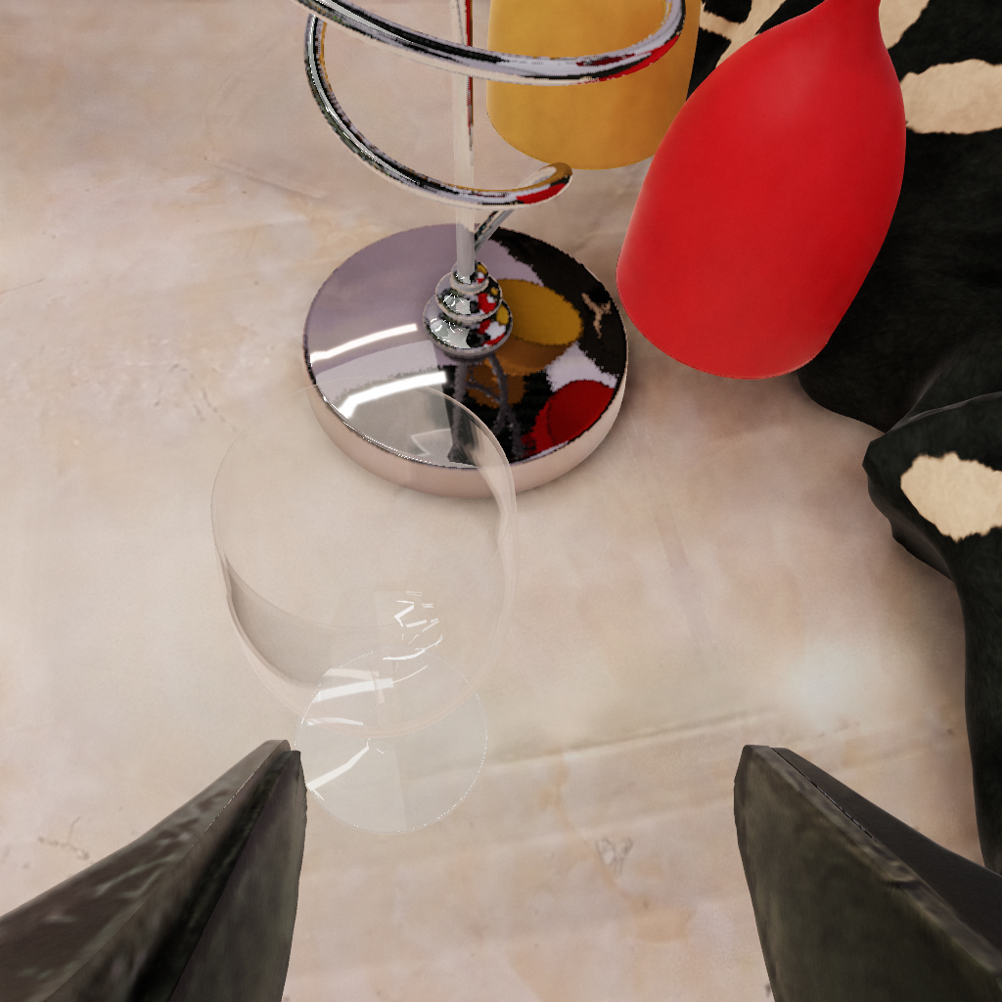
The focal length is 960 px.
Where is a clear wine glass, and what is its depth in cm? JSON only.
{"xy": [403, 497], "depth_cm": 26.5}
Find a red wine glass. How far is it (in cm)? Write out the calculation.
Location: (761, 277)
Opposite edges: (664, 135), (889, 225)
Apparent size = √((889 − 664)² + (225 − 135)²) = 242 px
Actual size ≈ 7.4 cm
Depth = focal length × actual size ÷ apparent size = 960 × 7.4 ÷ 242 = 29.4 cm
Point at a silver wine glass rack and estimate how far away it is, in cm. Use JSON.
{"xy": [450, 288], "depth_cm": 38.5}
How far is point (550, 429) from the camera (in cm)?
38.5
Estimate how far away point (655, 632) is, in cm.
36.4
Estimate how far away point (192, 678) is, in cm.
34.4
